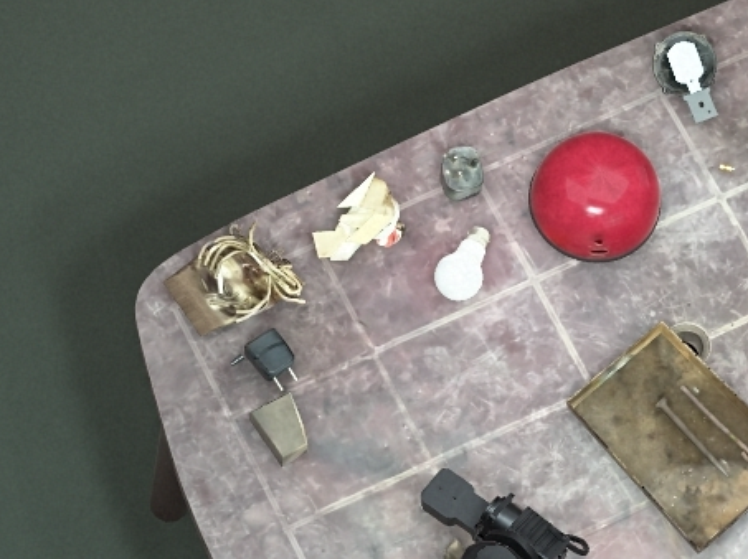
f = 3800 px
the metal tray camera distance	4.5 metres
